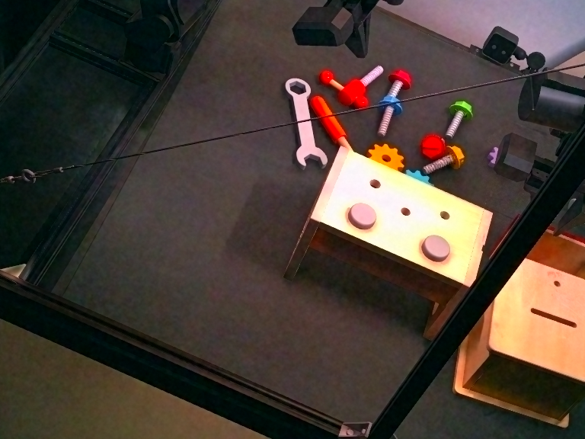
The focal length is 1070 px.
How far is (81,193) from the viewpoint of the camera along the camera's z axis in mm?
1319

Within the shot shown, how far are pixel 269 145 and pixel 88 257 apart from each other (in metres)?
0.318

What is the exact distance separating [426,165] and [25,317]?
24.05 inches

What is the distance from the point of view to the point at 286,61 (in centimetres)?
157.6

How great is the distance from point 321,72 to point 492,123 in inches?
10.65

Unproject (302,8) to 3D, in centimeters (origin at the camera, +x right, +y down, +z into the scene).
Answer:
(1.5, -32.6, 165.5)

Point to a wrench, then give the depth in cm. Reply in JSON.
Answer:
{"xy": [306, 136], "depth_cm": 148.2}

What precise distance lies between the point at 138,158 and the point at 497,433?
22.48 inches

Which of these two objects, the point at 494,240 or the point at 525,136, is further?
the point at 525,136

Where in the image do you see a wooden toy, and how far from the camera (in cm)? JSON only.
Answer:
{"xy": [325, 232], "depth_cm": 126.2}

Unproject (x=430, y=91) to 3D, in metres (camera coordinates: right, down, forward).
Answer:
(0.209, -0.193, 1.620)

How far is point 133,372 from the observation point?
129.5 cm

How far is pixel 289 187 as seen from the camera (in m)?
1.431

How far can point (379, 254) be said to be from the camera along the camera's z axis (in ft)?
4.109

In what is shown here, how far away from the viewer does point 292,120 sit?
1.508 metres

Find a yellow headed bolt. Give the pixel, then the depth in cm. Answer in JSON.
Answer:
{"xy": [451, 155], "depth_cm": 151.8}

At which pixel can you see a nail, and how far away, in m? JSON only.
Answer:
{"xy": [364, 216], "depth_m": 1.253}

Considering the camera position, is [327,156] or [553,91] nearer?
[553,91]

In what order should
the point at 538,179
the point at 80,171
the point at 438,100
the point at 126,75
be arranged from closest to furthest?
1. the point at 538,179
2. the point at 80,171
3. the point at 126,75
4. the point at 438,100

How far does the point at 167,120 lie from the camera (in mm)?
1445

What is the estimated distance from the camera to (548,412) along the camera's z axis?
1305mm

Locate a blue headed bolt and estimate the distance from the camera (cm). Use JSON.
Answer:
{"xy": [394, 110], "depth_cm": 154.9}
